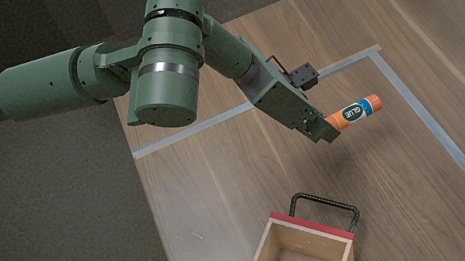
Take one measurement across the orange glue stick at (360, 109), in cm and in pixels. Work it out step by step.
Actual size ≈ 7.7 cm
Edge pixels: (337, 122), (380, 99)
Size in pixels = √((380 − 337)² + (122 − 99)²) = 49 px
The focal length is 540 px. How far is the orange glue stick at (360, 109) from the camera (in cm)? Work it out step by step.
Distance = focal length × actual size ÷ size in pixels = 540 × 7.7 ÷ 49 = 84.9 cm
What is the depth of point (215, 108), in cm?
96.0
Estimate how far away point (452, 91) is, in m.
0.91
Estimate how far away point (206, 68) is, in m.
1.02
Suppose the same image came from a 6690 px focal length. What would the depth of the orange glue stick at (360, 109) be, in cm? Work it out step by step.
Distance = focal length × actual size ÷ size in pixels = 6690 × 7.7 ÷ 49 = 1051.3 cm
